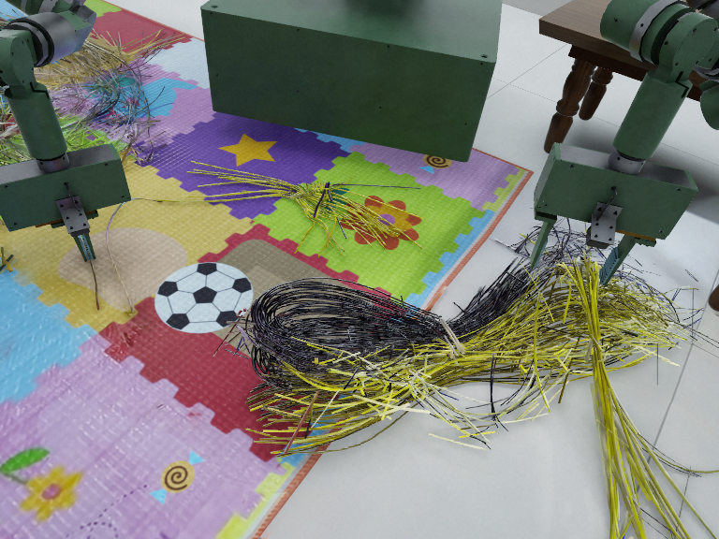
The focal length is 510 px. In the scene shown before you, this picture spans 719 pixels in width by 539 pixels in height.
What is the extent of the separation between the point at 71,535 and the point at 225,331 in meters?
0.28

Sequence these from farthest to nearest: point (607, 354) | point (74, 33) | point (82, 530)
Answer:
1. point (74, 33)
2. point (607, 354)
3. point (82, 530)

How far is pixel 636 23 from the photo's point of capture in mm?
501

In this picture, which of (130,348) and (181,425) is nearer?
(181,425)

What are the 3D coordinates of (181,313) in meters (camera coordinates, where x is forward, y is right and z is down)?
(0.715, -0.249, 0.061)

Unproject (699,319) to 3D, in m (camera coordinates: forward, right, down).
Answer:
(0.795, 0.528, 0.078)

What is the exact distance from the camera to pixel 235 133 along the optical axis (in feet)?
3.46

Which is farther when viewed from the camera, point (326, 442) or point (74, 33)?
point (74, 33)

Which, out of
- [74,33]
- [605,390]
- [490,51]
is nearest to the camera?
[605,390]

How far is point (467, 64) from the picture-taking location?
0.83 meters

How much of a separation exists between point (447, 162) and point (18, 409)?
828mm

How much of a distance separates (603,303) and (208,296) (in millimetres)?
577

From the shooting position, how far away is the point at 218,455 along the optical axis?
57.8 centimetres

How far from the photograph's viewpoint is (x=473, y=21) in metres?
0.95

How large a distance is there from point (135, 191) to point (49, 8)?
0.30 m

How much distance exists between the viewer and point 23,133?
23.85 inches

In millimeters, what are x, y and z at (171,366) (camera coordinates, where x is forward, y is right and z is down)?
(654, -239, 124)

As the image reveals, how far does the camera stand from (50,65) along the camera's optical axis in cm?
116.1

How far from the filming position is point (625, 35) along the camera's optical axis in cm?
51.4

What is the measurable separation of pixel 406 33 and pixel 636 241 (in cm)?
52.2

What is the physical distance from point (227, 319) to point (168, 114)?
0.58 meters

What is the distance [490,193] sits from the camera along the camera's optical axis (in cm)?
98.9

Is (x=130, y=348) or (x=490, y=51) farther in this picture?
(x=490, y=51)
